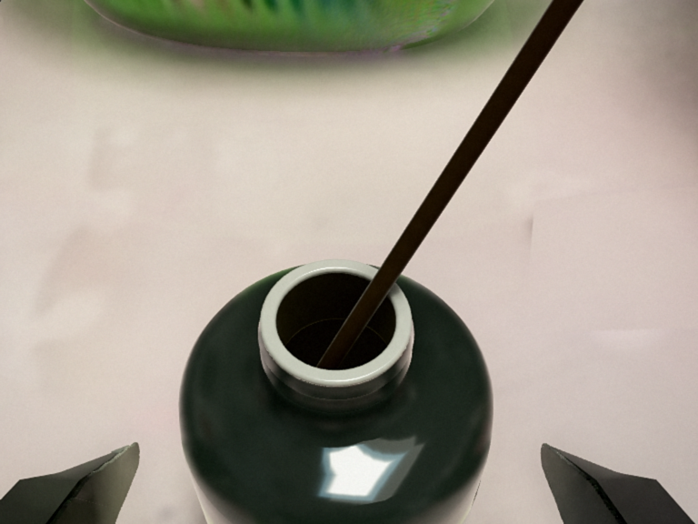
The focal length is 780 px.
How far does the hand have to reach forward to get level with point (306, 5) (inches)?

5.7

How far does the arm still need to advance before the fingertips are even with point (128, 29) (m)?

0.182

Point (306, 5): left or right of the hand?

left

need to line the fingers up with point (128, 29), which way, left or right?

left

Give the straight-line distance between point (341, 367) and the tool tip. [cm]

2.0

